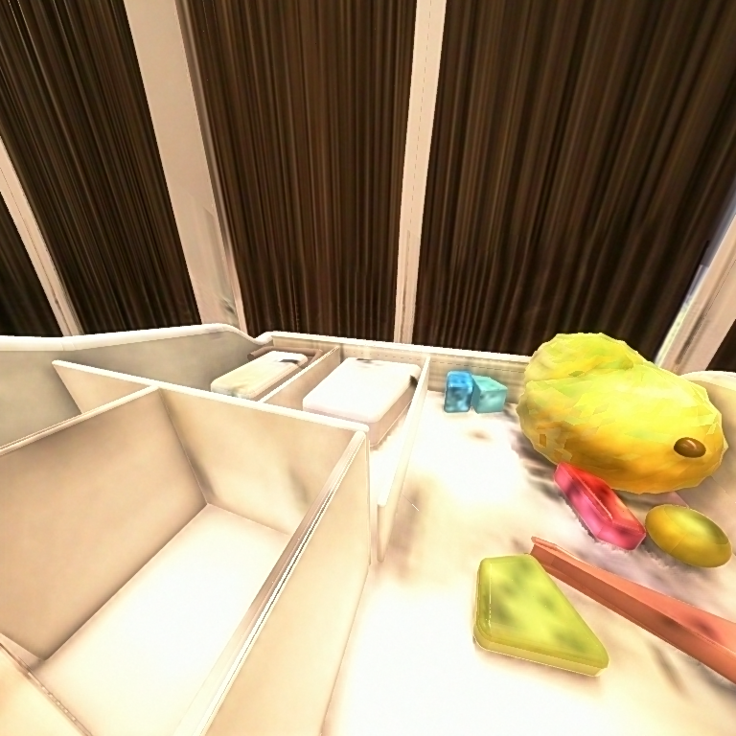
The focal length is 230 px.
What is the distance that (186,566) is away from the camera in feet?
0.200

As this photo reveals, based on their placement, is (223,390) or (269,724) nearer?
(269,724)

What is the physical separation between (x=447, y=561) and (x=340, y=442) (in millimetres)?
47

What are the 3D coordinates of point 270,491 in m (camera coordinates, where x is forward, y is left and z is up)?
(0.061, 0.025, -0.032)

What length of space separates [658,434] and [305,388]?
0.408 feet

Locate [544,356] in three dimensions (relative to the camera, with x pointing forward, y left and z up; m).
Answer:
(0.088, -0.066, 0.004)

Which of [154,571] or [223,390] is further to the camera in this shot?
[223,390]

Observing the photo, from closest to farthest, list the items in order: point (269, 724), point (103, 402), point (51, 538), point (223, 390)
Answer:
point (269, 724) → point (51, 538) → point (103, 402) → point (223, 390)

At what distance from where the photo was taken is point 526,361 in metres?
0.120

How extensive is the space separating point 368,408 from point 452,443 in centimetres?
4.0

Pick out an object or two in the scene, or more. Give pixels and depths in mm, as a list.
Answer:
- yellow-green block (543,627): 44 mm
- teal eraser (486,397): 116 mm
- yellow lumpy toy (601,425): 69 mm

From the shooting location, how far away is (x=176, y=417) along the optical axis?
0.062m

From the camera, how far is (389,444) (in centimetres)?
10.0

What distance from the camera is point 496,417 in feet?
0.385

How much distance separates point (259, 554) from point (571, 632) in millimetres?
70

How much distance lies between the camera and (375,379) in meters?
0.116

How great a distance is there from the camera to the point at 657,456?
0.063 m

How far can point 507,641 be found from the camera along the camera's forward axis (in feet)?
0.143
